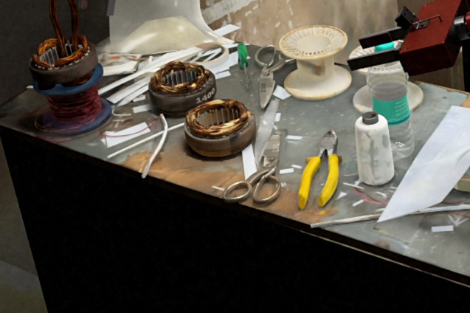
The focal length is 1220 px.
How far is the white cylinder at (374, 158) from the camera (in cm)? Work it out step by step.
Actual span ≈ 13.1 cm
Opposite edges: (371, 110), (377, 185)
Span in pixels = √((377 - 371)² + (185 - 110)²) = 75 px
Distance = focal length × actual span / span in pixels = 1220 × 13.1 / 75 = 213.1 cm
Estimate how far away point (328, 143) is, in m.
2.223
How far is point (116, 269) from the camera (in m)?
2.495
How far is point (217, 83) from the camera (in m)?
2.514
